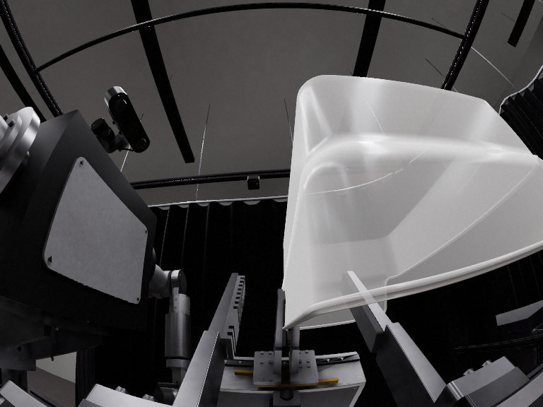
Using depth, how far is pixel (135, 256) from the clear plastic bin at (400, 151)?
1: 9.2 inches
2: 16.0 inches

2

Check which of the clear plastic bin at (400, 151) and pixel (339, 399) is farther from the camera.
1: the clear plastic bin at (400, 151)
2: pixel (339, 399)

2

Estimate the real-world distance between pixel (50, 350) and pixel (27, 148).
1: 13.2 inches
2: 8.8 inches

1

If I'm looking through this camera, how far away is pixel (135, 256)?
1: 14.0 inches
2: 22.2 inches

1

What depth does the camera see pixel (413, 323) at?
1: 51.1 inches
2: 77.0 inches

1

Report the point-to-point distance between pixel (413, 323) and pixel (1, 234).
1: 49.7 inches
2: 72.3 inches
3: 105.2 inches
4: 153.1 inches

2

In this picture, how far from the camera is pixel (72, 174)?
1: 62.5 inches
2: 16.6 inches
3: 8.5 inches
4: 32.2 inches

3

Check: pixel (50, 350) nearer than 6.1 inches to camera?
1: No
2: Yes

1

